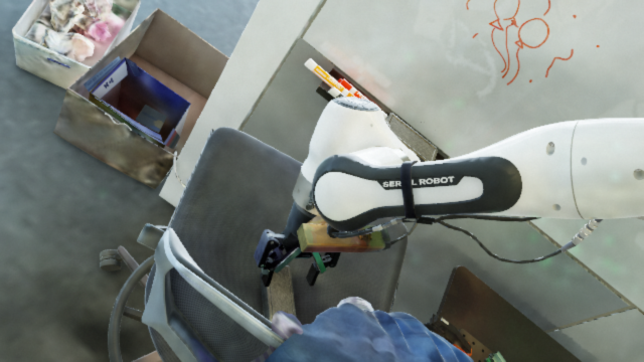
- What's the range from the camera to the orange marker at (x=330, y=82)? Reply in plain English.
- Roughly 1036 mm from the viewpoint.
- Distance of the blue box at (x=160, y=111) from the lens? Reply in plain English.
- The blue box at (x=160, y=111) sits about 1713 mm away.
- I'd like to know the distance between the spot at (x=360, y=246) and the blue box at (x=160, y=111). Reply in plain English.
- The distance is about 1155 mm.
- How far would I have to move to get from the orange marker at (x=330, y=82) to the spot at (x=449, y=324) in a straight line? Reply in plain English.
- ~522 mm
- I wonder if the spot at (x=552, y=151) is further away from the camera than the spot at (x=449, y=324). Yes or no?
- No.
- Depth of the spot at (x=555, y=20) from the viewer? Reply in plain English.
- 820 mm from the camera.
- I'm trying to figure out how much farther back the spot at (x=476, y=146) is than the spot at (x=360, y=246). Any idea? Reply in plain English.
- 279 mm more distance.
- What's the distance to the spot at (x=413, y=143) from the camera position? Reply in plain English.
- About 1043 mm.
